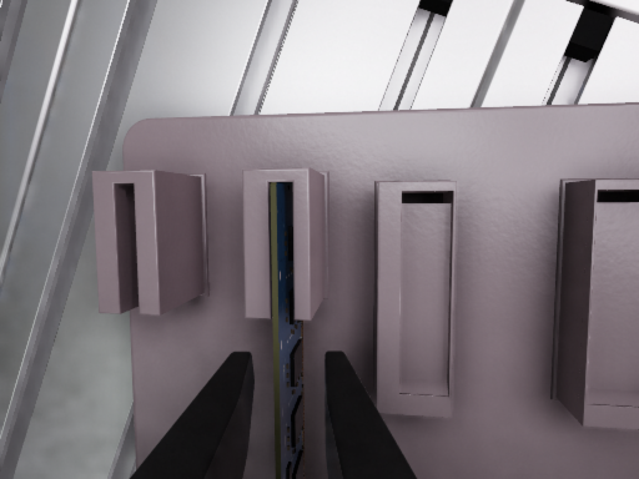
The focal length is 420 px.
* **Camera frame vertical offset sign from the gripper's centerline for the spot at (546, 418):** down
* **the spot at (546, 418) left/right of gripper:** right
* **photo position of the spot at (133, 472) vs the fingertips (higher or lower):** lower
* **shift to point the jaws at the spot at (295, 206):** right: 0.002 m and up: 0.033 m
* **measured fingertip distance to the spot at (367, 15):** 0.094 m
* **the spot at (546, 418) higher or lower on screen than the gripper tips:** lower
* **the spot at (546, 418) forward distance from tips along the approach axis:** 0.005 m
